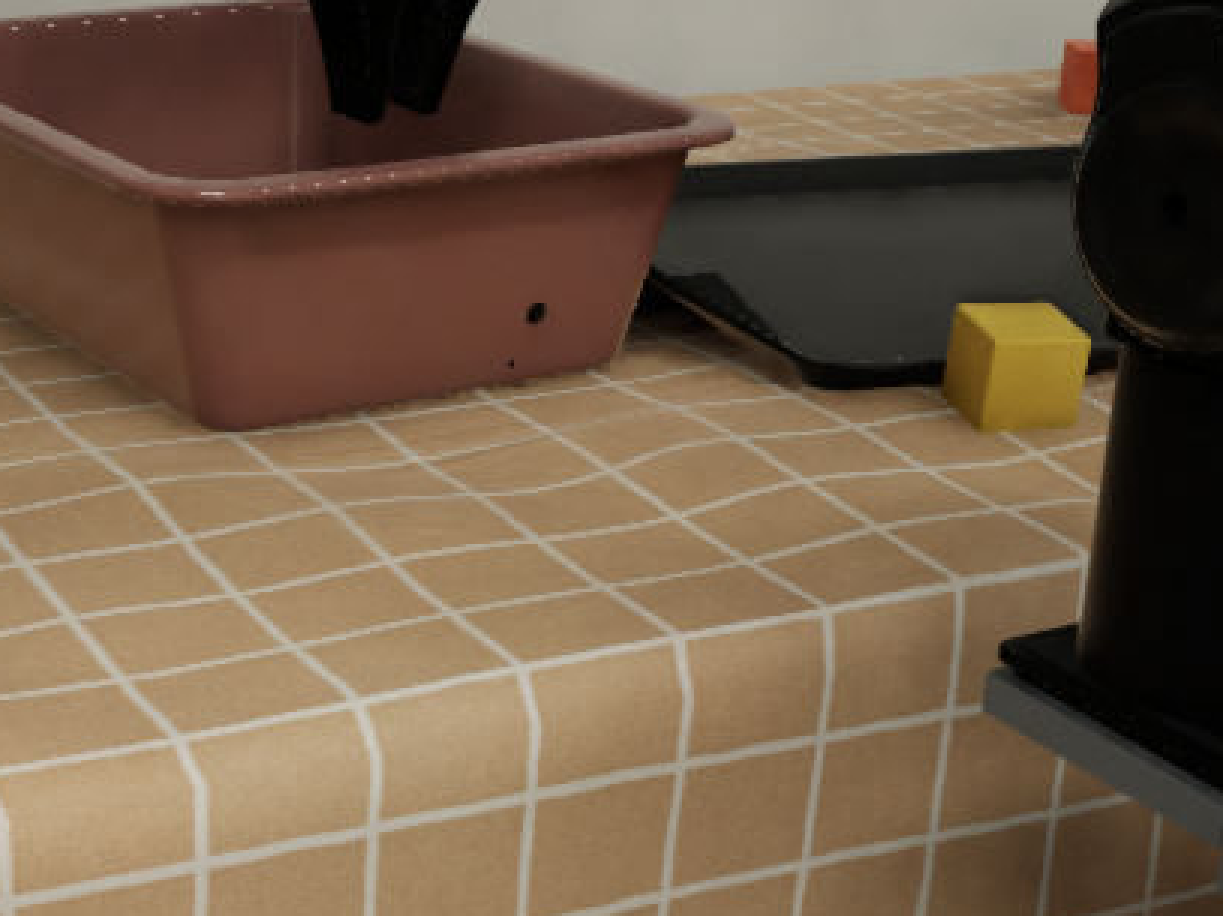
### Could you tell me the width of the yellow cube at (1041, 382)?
47 millimeters

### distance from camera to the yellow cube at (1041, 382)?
765 millimeters

